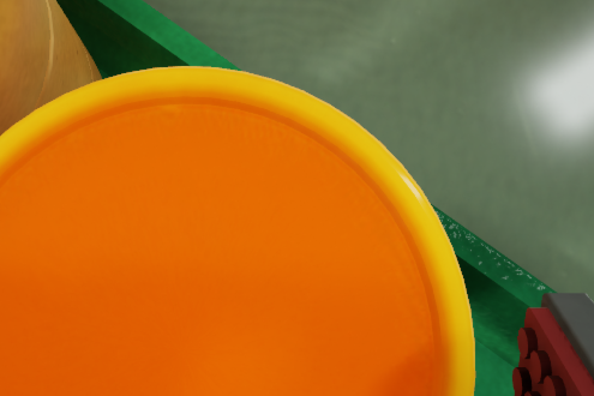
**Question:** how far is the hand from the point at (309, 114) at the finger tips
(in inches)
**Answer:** 1.3 in

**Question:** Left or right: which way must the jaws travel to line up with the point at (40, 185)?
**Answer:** left

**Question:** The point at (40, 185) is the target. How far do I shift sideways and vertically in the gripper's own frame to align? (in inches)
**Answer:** left: 0.6 in, up: 0.6 in

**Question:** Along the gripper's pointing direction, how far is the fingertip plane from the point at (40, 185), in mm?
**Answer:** 8 mm

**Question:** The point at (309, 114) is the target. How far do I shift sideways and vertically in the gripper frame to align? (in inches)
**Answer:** right: 0.7 in, up: 0.9 in

